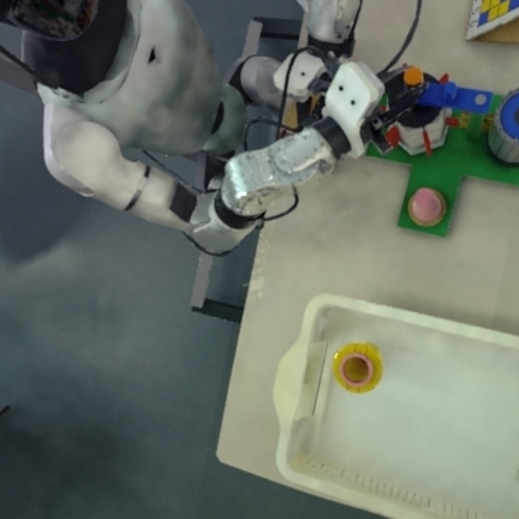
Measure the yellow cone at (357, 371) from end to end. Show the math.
Actual size ≈ 6.6 cm
Endpoints: (355, 342), (359, 393)
Size in the image = √((359 - 355)² + (393 - 342)²) = 51 px
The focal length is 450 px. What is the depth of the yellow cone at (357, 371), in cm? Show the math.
Depth = focal length × actual size / size in the image = 450 × 6.6 / 51 = 58.2 cm
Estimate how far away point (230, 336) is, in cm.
163.3
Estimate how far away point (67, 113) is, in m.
0.51
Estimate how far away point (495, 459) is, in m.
0.63
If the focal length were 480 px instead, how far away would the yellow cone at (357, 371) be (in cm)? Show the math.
Depth = focal length × actual size / size in the image = 480 × 6.6 / 51 = 62.1 cm
